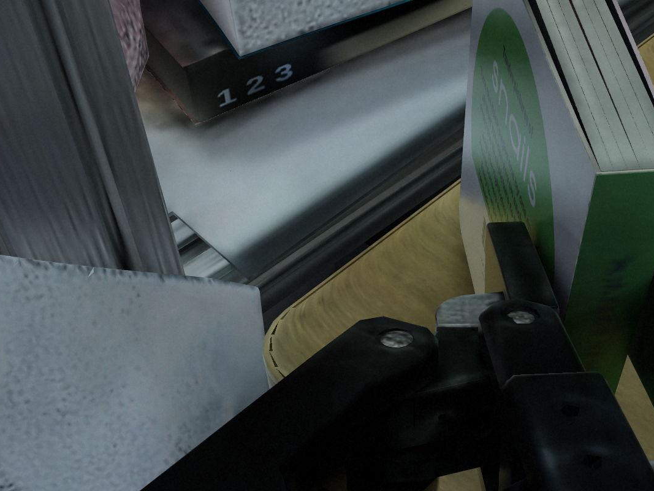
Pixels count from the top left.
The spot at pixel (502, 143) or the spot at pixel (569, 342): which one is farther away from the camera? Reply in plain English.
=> Looking at the spot at pixel (502, 143) and the spot at pixel (569, 342), the one further back is the spot at pixel (502, 143).
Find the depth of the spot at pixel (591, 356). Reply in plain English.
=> The spot at pixel (591, 356) lies at roughly 0.16 m from the camera.
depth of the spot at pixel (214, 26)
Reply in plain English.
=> The spot at pixel (214, 26) lies at roughly 0.38 m from the camera.
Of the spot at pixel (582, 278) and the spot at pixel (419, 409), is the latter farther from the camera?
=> No.
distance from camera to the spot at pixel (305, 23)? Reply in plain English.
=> The distance between the lens and the spot at pixel (305, 23) is 0.36 m.
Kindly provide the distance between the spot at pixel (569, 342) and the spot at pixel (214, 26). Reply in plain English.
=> Measured point to point, the spot at pixel (569, 342) and the spot at pixel (214, 26) are 0.30 m apart.
